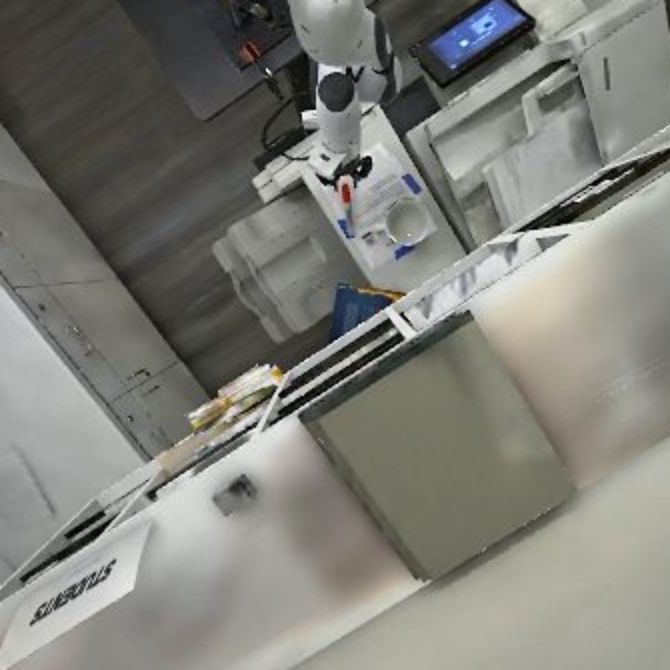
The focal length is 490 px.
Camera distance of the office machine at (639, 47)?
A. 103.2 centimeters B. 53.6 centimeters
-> A.
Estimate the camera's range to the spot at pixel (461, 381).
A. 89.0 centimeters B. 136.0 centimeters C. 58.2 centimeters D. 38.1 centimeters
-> C.
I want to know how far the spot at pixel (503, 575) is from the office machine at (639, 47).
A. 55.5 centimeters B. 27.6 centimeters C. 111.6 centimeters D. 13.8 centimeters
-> C.
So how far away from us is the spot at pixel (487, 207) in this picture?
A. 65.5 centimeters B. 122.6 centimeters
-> B.
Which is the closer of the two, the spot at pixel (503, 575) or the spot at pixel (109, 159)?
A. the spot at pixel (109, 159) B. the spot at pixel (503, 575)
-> B.
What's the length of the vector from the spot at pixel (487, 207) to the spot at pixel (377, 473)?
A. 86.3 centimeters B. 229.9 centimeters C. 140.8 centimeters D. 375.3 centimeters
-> A.
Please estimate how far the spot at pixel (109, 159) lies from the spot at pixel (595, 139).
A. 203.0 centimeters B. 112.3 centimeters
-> A.
